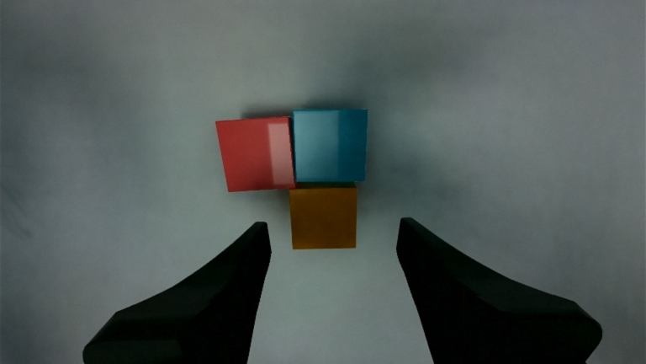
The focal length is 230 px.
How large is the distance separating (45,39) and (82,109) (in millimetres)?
45

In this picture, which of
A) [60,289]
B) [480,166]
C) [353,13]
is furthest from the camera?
[60,289]

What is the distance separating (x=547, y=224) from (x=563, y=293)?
0.240 feet

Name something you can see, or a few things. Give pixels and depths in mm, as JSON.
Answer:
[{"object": "red block", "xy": [246, 168], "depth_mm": 131}, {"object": "blue block", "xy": [342, 154], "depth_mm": 129}]

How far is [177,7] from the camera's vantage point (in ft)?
0.474

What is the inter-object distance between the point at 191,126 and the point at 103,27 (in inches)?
3.05

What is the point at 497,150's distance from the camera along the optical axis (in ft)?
0.556

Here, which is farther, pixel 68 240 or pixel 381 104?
pixel 68 240

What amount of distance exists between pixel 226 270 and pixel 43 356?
11.85 inches

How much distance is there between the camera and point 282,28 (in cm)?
14.8

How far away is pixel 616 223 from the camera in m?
0.185

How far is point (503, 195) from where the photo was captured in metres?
0.179

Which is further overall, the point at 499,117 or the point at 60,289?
the point at 60,289

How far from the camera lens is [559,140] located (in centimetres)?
16.8

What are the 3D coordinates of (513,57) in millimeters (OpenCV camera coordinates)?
(126, -82, 153)

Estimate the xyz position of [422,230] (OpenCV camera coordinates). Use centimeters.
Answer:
(4.4, 2.2, 10.3)

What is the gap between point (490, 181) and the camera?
0.176m

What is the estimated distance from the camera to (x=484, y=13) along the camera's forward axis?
5.76 inches
